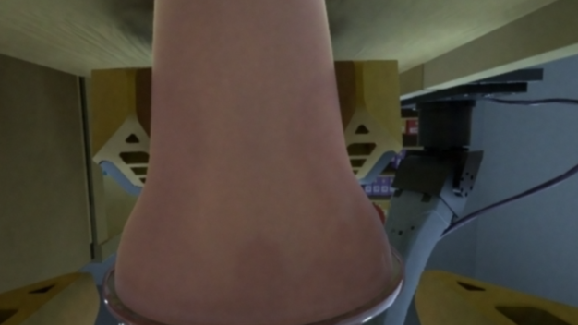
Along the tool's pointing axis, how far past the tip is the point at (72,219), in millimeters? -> 116 mm
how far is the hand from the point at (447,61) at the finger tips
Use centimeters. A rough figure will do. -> 18 cm
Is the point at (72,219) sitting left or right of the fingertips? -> left
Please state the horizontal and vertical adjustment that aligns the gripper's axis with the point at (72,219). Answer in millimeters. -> left 134 mm / down 62 mm
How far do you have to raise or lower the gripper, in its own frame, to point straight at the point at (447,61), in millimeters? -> up 46 mm
